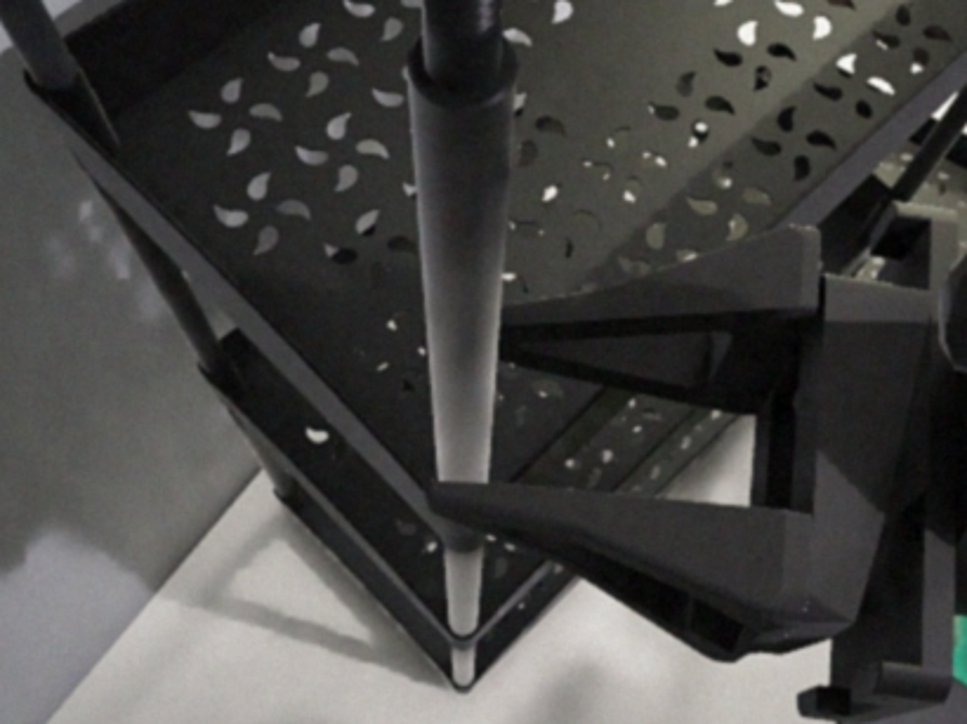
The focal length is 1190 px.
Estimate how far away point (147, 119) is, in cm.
39.4
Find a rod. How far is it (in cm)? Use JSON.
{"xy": [446, 97], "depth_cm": 13.2}
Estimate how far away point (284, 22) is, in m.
0.413
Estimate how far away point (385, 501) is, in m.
0.606
